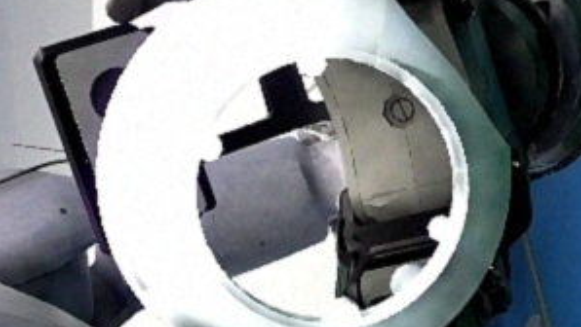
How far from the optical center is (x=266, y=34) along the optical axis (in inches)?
5.31

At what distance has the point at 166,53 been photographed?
142mm

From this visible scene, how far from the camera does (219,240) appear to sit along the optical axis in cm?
59.6

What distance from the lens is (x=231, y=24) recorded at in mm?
138

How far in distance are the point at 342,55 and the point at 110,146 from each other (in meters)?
0.043

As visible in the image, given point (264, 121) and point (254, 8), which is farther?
point (264, 121)

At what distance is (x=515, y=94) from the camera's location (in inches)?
9.79

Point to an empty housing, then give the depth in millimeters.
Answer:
(351, 20), 137 millimeters

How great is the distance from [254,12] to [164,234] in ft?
0.123

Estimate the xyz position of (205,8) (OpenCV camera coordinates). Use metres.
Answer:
(-0.014, -0.026, 0.145)

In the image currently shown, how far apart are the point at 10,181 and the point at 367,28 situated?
0.470 m

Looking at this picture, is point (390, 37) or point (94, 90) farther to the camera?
point (94, 90)

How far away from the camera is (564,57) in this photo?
282 millimetres

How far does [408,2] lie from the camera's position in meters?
0.209

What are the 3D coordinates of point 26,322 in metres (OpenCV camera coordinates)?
(-0.108, 0.065, 0.365)

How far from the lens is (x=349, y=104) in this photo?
0.732 ft

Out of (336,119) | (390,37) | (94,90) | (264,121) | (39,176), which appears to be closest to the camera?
(390,37)

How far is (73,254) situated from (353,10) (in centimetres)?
42.9
